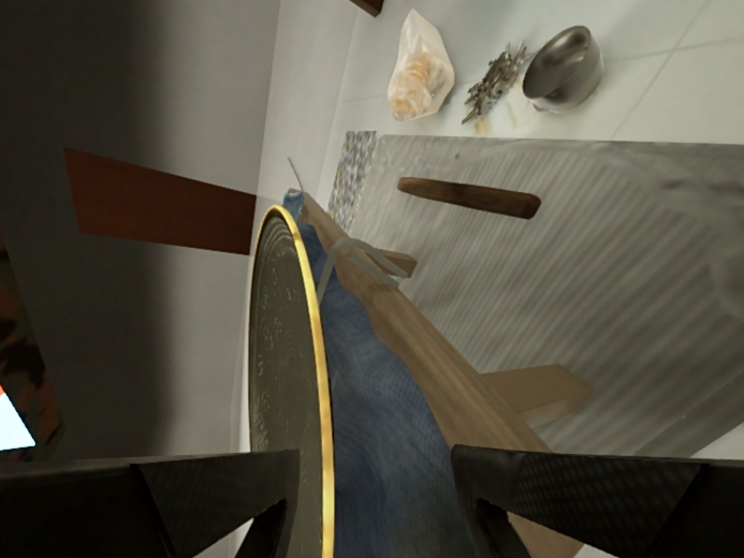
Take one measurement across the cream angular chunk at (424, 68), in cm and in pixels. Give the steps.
Physical size: about 11.4 cm
Edges: (397, 62), (454, 75)
Apparent size = sqrt((454 - 397)^2 + (75 - 62)^2) = 58 px
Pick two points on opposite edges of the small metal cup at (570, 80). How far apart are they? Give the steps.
Physical size: about 7.8 cm
Edges: (544, 46), (586, 100)
Apparent size = sqrt((586 - 544)^2 + (100 - 46)^2) = 68 px
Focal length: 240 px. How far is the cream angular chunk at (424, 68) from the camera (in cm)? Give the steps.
Distance = focal length * physical size / apparent size = 240 * 11.4 / 58 = 47.2 cm
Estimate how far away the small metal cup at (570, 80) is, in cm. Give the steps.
Distance = focal length * physical size / apparent size = 240 * 7.8 / 68 = 27.5 cm
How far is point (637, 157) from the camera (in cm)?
24.4
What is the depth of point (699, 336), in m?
0.206
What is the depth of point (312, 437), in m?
0.186
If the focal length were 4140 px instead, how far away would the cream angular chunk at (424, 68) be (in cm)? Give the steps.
Distance = focal length * physical size / apparent size = 4140 * 11.4 / 58 = 813.7 cm
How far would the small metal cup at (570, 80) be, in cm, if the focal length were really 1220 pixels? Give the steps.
Distance = focal length * physical size / apparent size = 1220 * 7.8 / 68 = 139.9 cm
